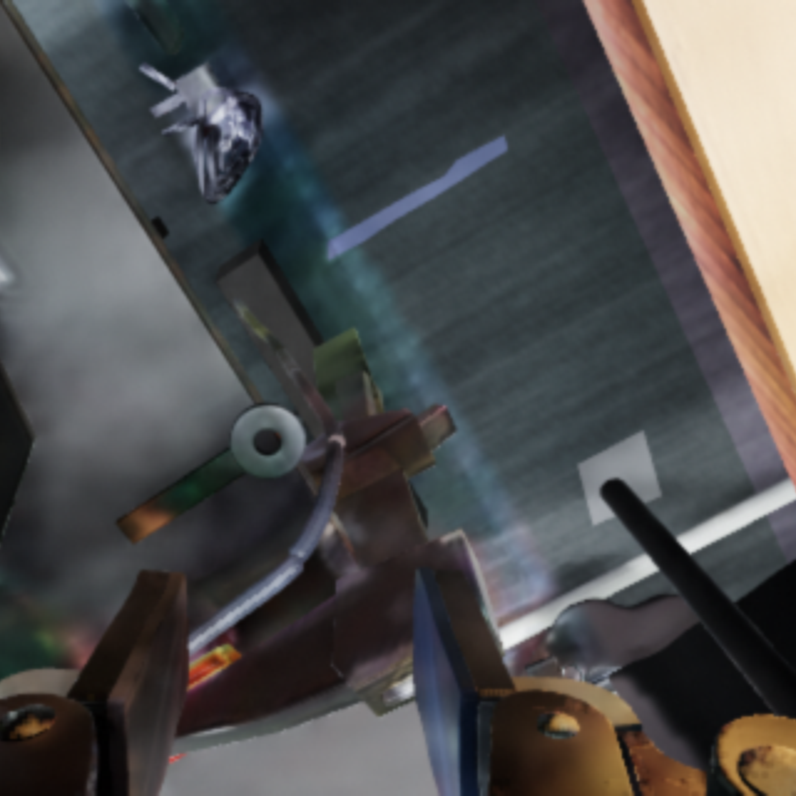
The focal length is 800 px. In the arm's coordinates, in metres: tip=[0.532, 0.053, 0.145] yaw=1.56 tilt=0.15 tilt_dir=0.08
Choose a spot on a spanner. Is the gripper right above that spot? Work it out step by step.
Spanner: pixel (167, 503)
Where the gripper would land: (295, 440)
Error right in the picture ~ -0.033 m
Error up in the picture ~ -0.017 m
Picture right, in the arm's axes = (cos(yaw), sin(yaw)) = (cos(1.56), sin(1.56)) = (0.011, 1.000)
Picture up, in the arm's axes = (-sin(yaw), cos(yaw)) = (-1.000, 0.011)
Move = error right * picture right + error up * picture up = -0.033 * (0.011, 1.000) + (-0.017) * (-1.000, 0.011) = (0.017, -0.033) m
Target = tip + move = (0.532, 0.053) + (0.017, -0.033) = (0.549, 0.020) m
Distance to move = sqrt(0.017**2 + (-0.033)**2) = 0.037 m
Lined up (within 0.02 m)? 0.037 >= 0.02, so no
